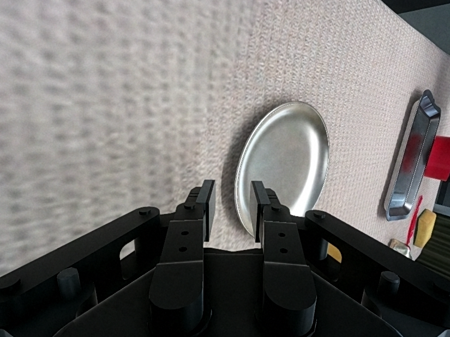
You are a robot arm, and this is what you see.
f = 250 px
What's the move from fingertips to pixel column 299, row 110, per gripper axis? The fingertips will meet pixel column 299, row 110 after a gripper-frame move of 63 mm right, 46 mm up and 99 mm forward.
teleop check: sideways distance from claw to pixel column 238, row 184? I need to move sideways to line up with pixel column 238, row 184, and the move is 5 mm right.
Pixel column 290, row 157: still ahead of the fingertips after they advance 50 mm in the direction they face? Yes.
gripper has to go right for pixel column 290, row 157? Yes.
Quick check: fingertips to pixel column 238, row 184, along the approach axis, how far? The fingertips would come level with pixel column 238, row 184 after a forward move of 54 mm.
